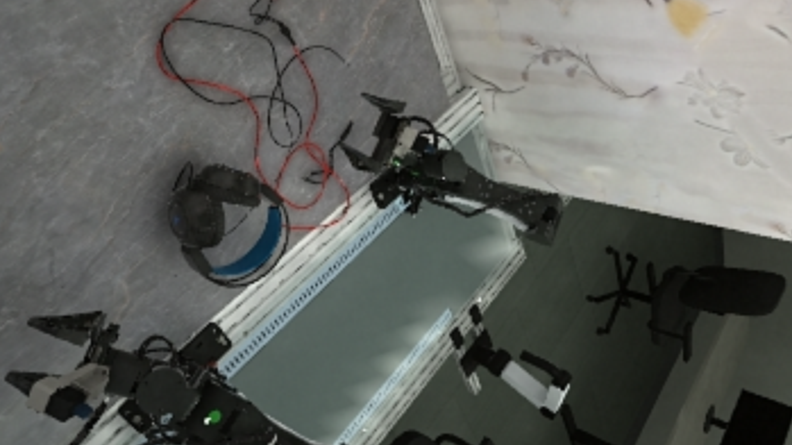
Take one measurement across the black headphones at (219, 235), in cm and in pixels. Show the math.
Physical size ≈ 18.2 cm
Opposite edges: (201, 274), (251, 173)
Size in pixels = √((251 − 201)² + (274 − 173)²) = 113 px
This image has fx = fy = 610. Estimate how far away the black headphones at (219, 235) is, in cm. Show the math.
Depth = focal length × physical size ÷ size in pixels = 610 × 18.2 ÷ 113 = 98.2 cm
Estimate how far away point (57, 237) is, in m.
0.89
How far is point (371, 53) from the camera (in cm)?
129.2
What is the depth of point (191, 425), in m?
0.82
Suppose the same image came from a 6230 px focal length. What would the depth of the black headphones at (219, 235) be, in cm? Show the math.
Depth = focal length × physical size ÷ size in pixels = 6230 × 18.2 ÷ 113 = 1003.4 cm
